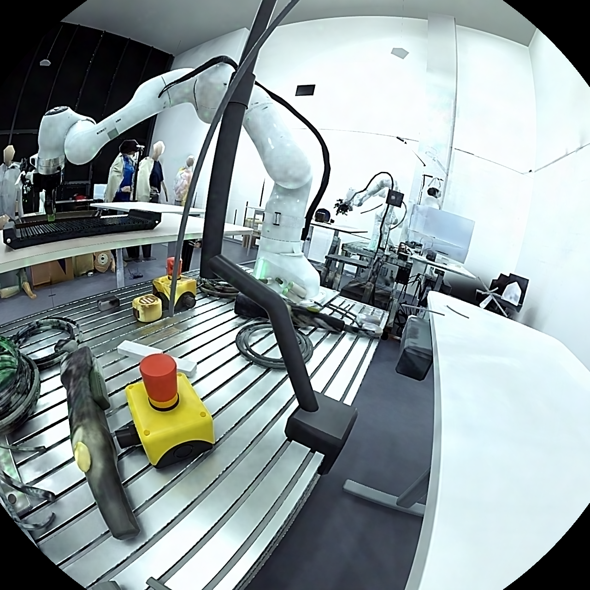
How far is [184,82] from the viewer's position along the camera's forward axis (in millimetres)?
438

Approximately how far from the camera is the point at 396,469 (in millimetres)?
928

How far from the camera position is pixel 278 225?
23.63 inches

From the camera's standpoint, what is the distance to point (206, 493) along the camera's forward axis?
0.17 m

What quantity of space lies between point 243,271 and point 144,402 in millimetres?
166

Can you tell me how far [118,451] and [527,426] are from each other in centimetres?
47.8

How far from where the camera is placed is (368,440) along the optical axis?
3.627 feet

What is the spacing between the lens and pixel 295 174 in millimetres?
505

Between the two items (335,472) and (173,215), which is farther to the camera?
(173,215)

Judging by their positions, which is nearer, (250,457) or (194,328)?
(250,457)

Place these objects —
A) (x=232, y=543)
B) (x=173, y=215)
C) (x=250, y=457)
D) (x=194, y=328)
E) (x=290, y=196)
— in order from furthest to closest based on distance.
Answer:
1. (x=173, y=215)
2. (x=290, y=196)
3. (x=194, y=328)
4. (x=250, y=457)
5. (x=232, y=543)

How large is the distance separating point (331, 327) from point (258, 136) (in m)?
0.49

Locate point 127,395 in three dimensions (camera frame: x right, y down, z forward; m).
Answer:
(-0.166, 0.099, 0.194)

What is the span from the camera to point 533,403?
0.740ft

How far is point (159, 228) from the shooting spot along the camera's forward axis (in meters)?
0.68

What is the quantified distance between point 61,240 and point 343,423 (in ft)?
2.27

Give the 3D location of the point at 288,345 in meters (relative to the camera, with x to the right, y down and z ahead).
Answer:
(-0.007, 0.051, 0.249)
